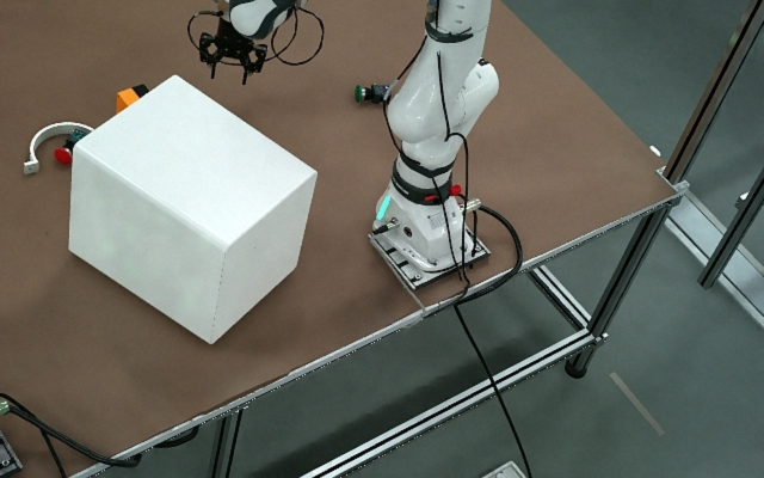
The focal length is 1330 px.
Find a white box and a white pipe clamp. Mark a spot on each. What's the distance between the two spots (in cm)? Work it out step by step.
White box: at (188, 251), depth ≈ 236.3 cm
White pipe clamp: at (68, 126), depth ≈ 278.8 cm
Gap in the image plane ≈ 40.4 cm
Depth gap = 278.8 - 236.3 = 42.5 cm
Distance = √(gap in the image plane² + depth gap²) = √(40.4² + 42.5²) = 58.6 cm
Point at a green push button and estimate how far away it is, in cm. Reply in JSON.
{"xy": [363, 95], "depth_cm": 302.0}
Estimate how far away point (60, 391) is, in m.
2.395
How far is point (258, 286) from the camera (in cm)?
253.6
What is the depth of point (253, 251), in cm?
241.4
